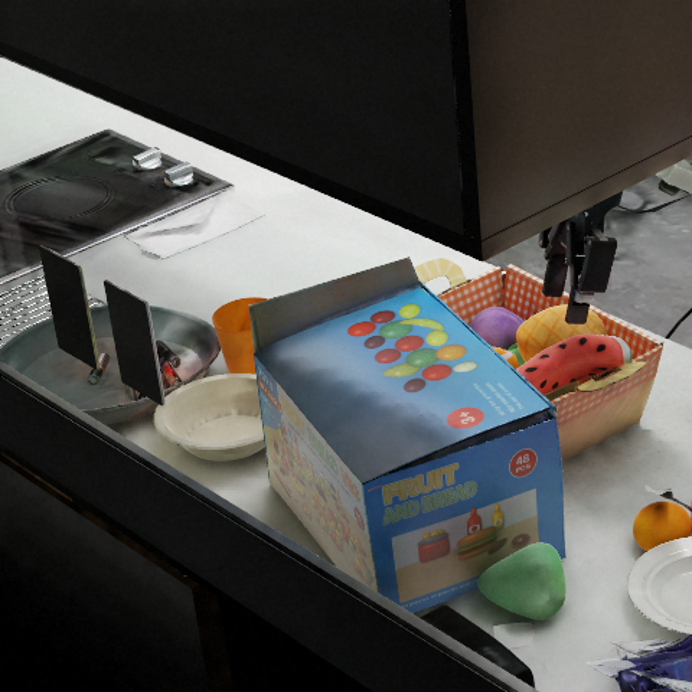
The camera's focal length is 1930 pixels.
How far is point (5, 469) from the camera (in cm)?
217.3
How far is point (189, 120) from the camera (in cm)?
159.7
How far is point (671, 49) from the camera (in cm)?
144.6
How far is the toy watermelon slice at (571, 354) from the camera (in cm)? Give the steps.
True size ≈ 4.7 cm
Edges: (565, 338), (581, 380)
Size in the image = √((581 − 565)² + (380 − 338)²) = 45 px
Depth = focal length × true size ÷ size in the image = 1930 × 4.7 ÷ 45 = 201.6 cm
